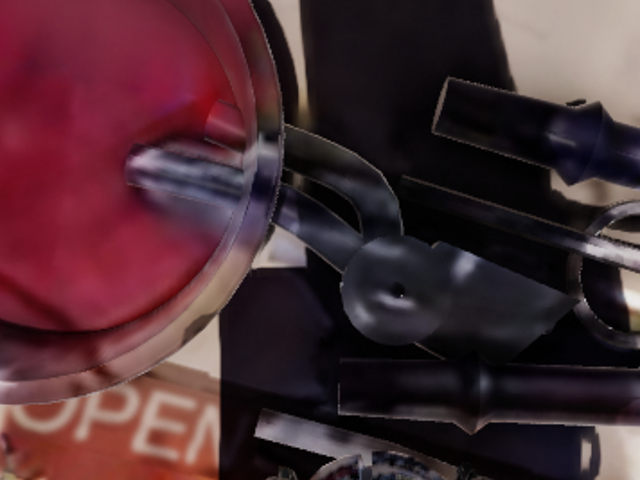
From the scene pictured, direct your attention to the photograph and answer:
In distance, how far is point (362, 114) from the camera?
0.653ft

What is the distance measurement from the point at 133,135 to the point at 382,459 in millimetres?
109

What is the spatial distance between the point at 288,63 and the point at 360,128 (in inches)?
1.03

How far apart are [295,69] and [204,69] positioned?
0.081 feet

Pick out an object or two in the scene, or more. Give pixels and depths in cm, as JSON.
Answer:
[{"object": "dark collared rod", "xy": [470, 387], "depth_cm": 17.7}, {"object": "thin rod", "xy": [547, 229], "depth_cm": 18.8}, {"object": "pliers", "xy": [401, 310], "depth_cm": 18.4}, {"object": "dark collared cylinder", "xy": [597, 148], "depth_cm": 17.6}]

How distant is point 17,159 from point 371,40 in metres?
0.101

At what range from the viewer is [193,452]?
7.82 inches

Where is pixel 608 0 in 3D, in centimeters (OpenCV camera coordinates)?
(7.9, -6.5, 19.8)

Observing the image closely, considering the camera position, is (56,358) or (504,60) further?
(504,60)

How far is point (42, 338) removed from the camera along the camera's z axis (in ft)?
0.629

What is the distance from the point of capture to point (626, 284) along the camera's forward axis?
197mm

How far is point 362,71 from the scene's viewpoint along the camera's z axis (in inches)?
7.84

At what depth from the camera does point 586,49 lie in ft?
0.650

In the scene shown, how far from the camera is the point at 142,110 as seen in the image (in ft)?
0.644

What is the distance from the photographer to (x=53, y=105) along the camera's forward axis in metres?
0.197

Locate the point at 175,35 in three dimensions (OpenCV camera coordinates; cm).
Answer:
(-3.8, -5.4, 19.6)
